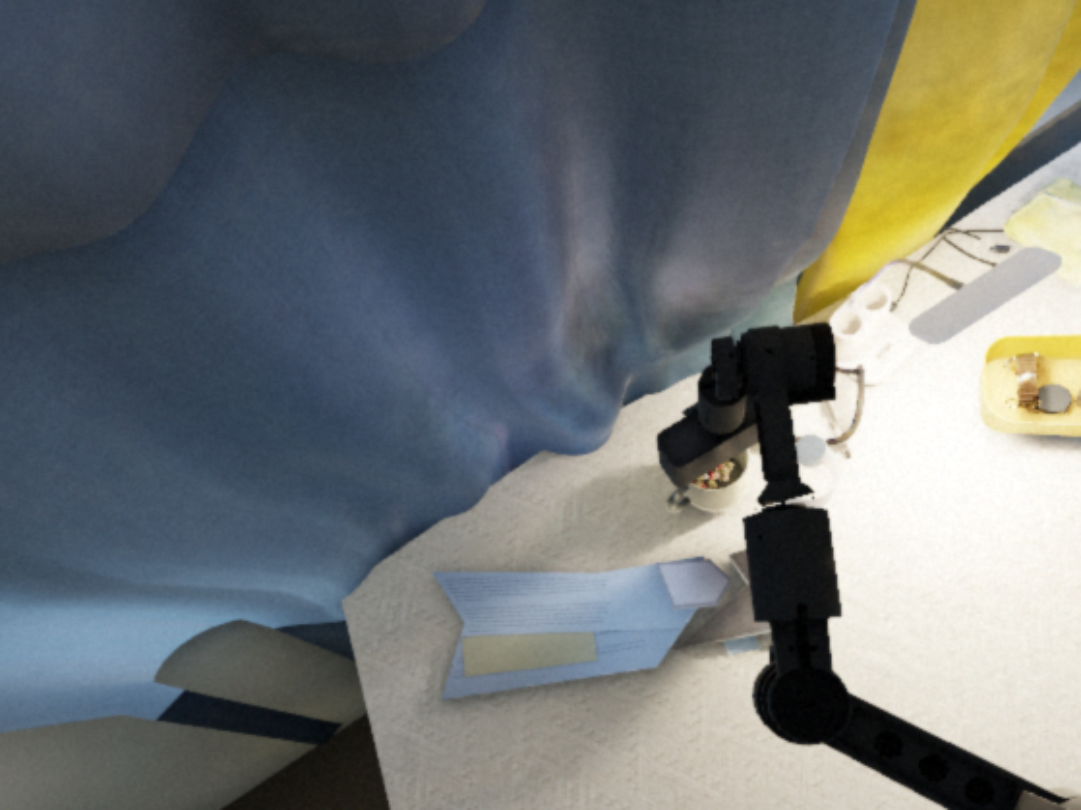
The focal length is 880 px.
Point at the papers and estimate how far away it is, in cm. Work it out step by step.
Pixel: (610, 617)
Edge pixels: (460, 634), (690, 620)
Apparent size = sqrt((690 - 460)^2 + (634 - 620)^2) = 230 px
Real size ≈ 29.7 cm
Distance = focal length * real size / apparent size = 880 * 29.7 / 230 = 113.6 cm
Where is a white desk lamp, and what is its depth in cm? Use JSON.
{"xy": [876, 347], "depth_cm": 114.3}
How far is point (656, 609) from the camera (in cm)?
110.8
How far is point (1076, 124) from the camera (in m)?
1.380
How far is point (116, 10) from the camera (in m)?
0.424
